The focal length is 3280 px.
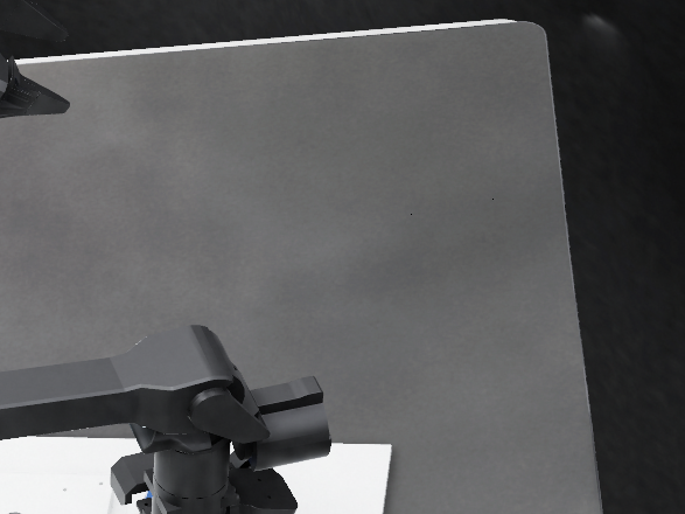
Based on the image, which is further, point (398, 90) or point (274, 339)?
point (398, 90)

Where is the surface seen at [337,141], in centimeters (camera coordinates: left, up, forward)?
(0.4, 10.6, 302.1)

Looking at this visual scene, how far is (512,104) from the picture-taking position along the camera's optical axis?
3036mm

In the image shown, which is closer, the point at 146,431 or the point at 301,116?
the point at 146,431

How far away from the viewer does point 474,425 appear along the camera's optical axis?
275.1 cm

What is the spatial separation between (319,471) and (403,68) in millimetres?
515

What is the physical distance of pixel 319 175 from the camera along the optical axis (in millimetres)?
2991

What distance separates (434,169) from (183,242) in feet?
0.783

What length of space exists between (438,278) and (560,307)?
11.5 cm

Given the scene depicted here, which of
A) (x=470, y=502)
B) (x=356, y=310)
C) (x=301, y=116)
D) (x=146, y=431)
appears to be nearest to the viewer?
(x=146, y=431)

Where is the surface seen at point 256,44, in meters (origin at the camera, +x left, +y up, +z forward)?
(0.082, 0.202, 3.131)

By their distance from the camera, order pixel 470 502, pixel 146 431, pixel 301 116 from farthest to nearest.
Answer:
pixel 301 116, pixel 470 502, pixel 146 431

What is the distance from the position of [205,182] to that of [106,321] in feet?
0.625

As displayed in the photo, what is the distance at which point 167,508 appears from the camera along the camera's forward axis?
8.133ft

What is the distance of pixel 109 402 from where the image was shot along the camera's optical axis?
2.388 meters

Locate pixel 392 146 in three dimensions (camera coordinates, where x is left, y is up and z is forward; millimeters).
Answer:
(-46, 101, 3010)

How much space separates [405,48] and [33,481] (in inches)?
24.61

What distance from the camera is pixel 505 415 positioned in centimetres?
275.7

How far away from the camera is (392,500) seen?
8.857 ft

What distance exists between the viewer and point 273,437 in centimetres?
246.9

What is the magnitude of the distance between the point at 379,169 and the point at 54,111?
16.70 inches

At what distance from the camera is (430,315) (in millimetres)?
2849

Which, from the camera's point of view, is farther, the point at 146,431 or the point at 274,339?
the point at 274,339
